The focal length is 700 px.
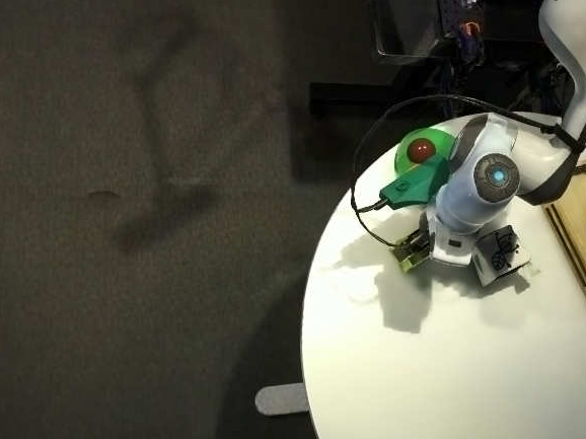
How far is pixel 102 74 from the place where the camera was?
7.156ft

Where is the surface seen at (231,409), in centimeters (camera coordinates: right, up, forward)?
(-16.7, -51.8, 192.2)

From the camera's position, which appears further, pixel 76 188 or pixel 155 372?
pixel 76 188

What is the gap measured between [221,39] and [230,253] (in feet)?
2.404

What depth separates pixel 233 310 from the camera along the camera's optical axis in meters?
2.010

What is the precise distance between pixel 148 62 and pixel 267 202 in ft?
1.939

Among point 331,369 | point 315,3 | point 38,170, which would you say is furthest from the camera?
point 315,3

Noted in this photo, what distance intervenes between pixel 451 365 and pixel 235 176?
1.052 metres

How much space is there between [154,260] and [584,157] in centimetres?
117.8

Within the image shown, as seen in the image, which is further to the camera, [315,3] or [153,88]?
[315,3]

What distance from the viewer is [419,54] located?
1.460m

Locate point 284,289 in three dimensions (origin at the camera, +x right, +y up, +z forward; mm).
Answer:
(-25, -205, 2056)

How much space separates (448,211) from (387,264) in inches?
11.39

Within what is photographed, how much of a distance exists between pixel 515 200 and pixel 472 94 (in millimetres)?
897

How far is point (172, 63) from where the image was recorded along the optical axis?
2.235 m

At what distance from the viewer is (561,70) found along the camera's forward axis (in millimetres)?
1517

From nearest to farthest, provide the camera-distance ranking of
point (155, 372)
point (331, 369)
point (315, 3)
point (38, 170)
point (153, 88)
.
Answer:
point (331, 369) < point (155, 372) < point (38, 170) < point (153, 88) < point (315, 3)

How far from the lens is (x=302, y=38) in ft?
7.710

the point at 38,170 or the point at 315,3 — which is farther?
the point at 315,3

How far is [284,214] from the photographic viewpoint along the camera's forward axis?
213.3 cm

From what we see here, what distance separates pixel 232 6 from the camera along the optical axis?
2.343 m

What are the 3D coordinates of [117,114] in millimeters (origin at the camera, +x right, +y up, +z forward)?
(-537, 322, 2146)

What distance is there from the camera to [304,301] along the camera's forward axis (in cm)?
128.4
